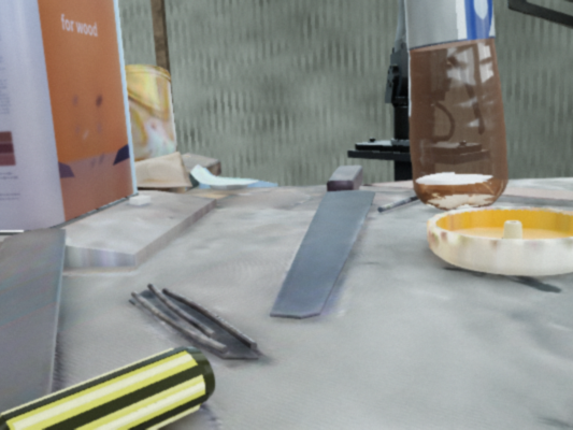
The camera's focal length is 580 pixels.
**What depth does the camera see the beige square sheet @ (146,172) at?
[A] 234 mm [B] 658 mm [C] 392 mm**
B

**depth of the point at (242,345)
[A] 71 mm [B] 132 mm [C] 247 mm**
C

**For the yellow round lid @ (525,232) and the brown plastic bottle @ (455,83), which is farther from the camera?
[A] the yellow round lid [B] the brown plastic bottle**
B

